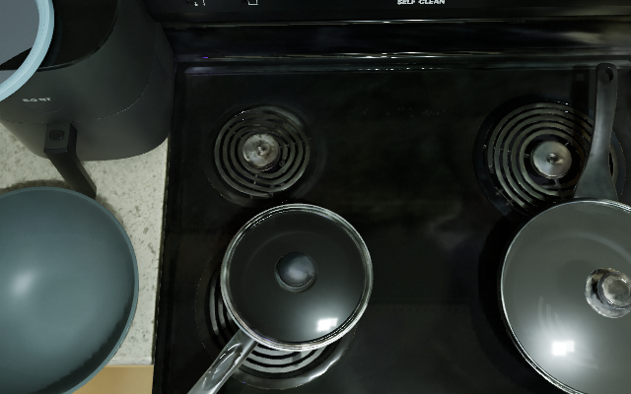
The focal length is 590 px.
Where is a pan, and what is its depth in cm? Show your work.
Position in the image: (604, 106)
Opposite edges: (594, 197), (606, 63)
Apparent size = sqrt((606 - 594)^2 + (197 - 63)^2) = 135 px
Physical size ≈ 19.8 cm
Depth = focal length * physical size / apparent size = 590 * 19.8 / 135 = 86.5 cm
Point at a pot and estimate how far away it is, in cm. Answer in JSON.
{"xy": [222, 372], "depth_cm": 72.3}
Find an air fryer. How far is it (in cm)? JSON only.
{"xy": [108, 142], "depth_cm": 89.4}
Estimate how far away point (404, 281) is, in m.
0.853
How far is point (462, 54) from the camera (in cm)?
95.2
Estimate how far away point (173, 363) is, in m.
0.824
